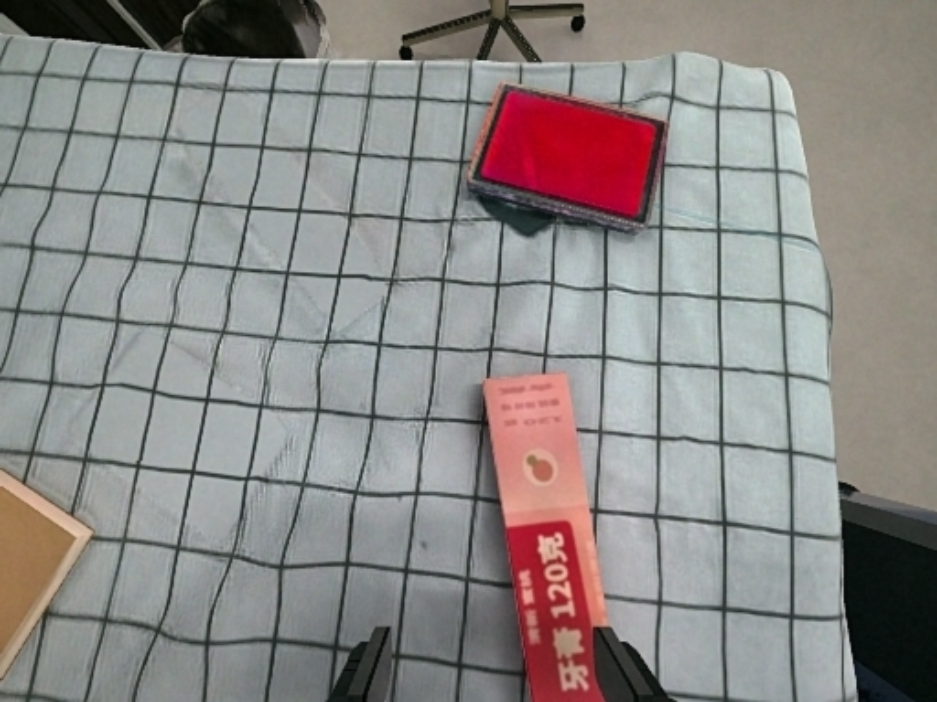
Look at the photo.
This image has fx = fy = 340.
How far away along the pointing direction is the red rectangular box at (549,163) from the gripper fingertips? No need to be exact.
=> 5 cm ahead.
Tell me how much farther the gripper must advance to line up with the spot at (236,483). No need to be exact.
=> It's 7 cm.
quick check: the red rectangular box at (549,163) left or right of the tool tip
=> Pretty sure it's right.
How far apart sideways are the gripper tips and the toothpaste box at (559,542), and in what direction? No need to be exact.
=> My estimate is 4 cm right.
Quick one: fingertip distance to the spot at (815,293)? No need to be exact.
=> Estimated at 29 cm.
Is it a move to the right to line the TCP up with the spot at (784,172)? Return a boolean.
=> true
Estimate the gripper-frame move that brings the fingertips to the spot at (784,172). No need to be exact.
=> Move 21 cm right, 26 cm up and 5 cm forward.
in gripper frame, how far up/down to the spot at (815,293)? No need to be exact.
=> Go 18 cm up.
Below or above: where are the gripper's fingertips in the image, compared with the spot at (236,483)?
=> In the image, the gripper's fingertips are below the spot at (236,483).
